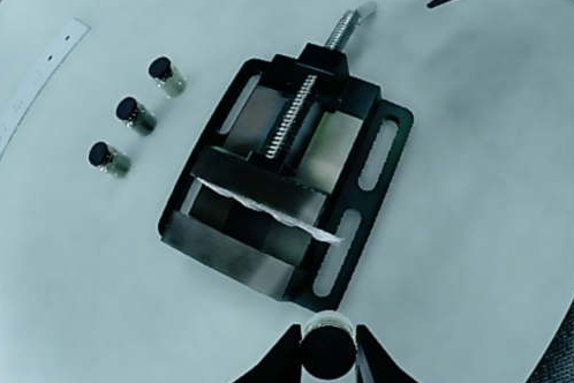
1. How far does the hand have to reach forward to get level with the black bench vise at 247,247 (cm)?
5.4 cm
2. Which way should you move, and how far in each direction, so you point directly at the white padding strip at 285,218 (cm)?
left by 2.2 cm / up by 2.3 cm
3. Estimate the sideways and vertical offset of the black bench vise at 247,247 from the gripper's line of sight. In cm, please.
left by 4.2 cm / up by 0.9 cm
